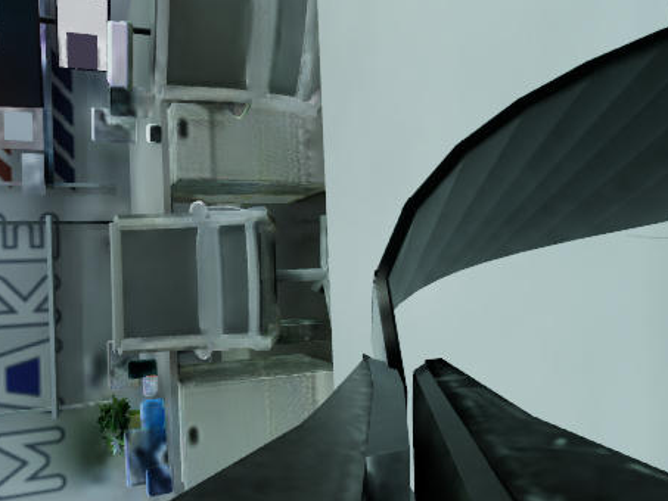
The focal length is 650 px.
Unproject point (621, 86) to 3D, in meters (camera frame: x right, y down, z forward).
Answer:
(0.044, -0.025, 0.096)

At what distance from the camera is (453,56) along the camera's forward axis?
62.9cm

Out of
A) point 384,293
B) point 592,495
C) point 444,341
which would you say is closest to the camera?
point 592,495

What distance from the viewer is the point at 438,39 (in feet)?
2.143

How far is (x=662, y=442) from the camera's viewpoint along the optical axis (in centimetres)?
40.9

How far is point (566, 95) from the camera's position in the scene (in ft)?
0.291

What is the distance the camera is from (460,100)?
61.9 centimetres

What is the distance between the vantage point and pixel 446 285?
651 mm

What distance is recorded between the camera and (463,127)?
615 millimetres

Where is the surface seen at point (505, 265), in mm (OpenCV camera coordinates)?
(150, 14, 560)

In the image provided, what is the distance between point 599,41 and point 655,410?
10.16 inches

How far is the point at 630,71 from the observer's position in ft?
0.297

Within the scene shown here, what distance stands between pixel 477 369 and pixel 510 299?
8.7 centimetres

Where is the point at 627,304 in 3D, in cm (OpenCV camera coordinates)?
(20.2, 3.7, 43.4)

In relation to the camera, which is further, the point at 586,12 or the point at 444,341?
the point at 444,341

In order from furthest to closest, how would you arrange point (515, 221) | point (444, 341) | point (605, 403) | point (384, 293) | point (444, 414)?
point (444, 341) → point (605, 403) → point (515, 221) → point (384, 293) → point (444, 414)

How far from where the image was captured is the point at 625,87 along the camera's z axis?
98 millimetres

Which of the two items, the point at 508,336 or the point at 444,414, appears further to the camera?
the point at 508,336

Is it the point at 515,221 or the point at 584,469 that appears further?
the point at 515,221

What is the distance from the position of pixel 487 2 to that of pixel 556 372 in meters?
0.330

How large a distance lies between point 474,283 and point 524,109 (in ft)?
1.748

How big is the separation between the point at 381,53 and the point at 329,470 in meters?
0.774

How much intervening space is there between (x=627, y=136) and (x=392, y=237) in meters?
0.071
